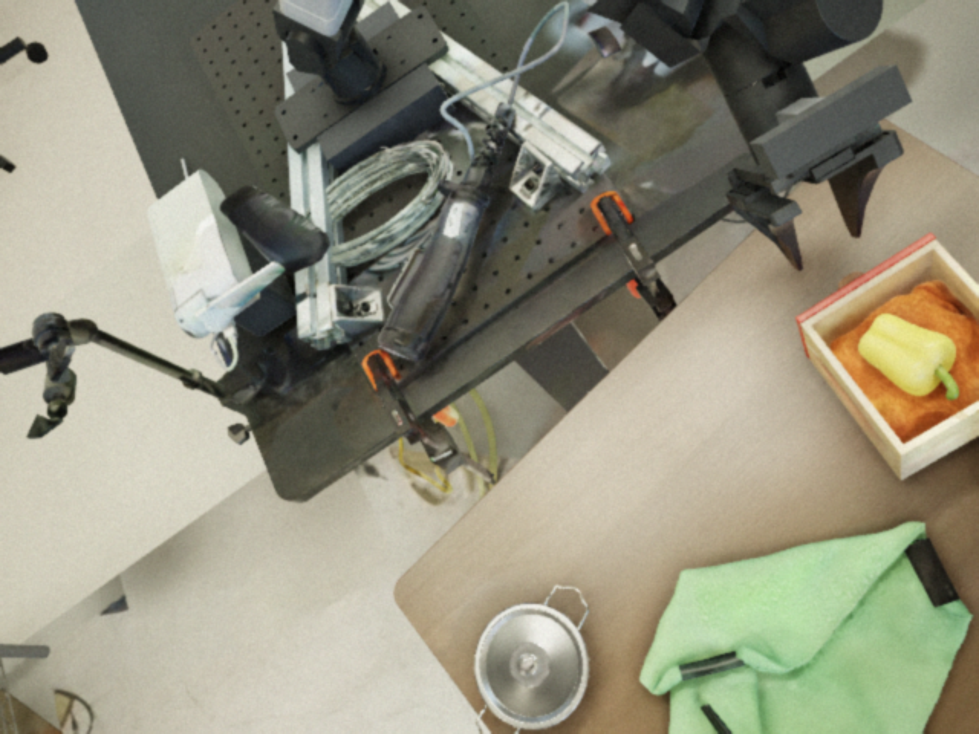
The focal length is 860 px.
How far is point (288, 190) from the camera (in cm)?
96.9
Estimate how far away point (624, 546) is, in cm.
74.0
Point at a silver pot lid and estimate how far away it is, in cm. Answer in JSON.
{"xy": [537, 665], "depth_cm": 70.2}
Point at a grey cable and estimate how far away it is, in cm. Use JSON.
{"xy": [514, 86], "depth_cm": 83.9}
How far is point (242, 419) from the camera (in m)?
1.827
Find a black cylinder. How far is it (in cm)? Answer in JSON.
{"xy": [407, 298], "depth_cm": 80.4}
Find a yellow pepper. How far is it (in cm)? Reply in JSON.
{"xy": [913, 349], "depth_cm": 61.0}
